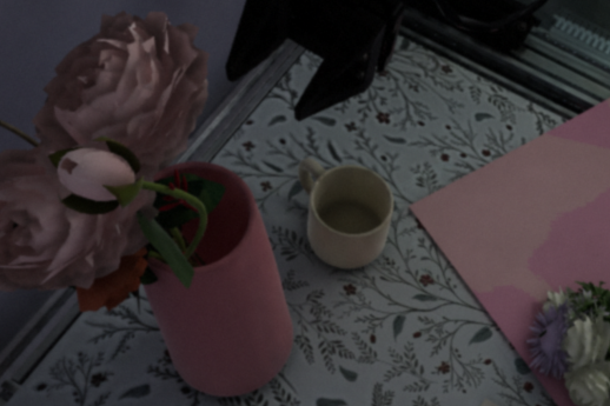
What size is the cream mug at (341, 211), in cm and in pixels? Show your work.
Actual size ~ 11.5 cm
Edge pixels: (333, 265), (349, 164)
Size in pixels = sqrt((349 - 333)**2 + (265 - 164)**2) = 102 px
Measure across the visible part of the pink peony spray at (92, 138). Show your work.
Actual size ~ 11.1 cm
Edge pixels: (90, 38), (95, 278)
Size in pixels = sqrt((95 - 90)**2 + (278 - 38)**2) = 240 px
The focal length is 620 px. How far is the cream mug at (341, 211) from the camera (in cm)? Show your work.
Distance from the camera = focal length * actual size / size in pixels = 620 * 11.5 / 102 = 69.9 cm
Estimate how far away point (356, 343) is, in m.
0.69
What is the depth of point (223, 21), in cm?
77.1
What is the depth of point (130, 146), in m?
0.27
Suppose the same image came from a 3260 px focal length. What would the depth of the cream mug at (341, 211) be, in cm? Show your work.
Distance from the camera = focal length * actual size / size in pixels = 3260 * 11.5 / 102 = 367.5 cm
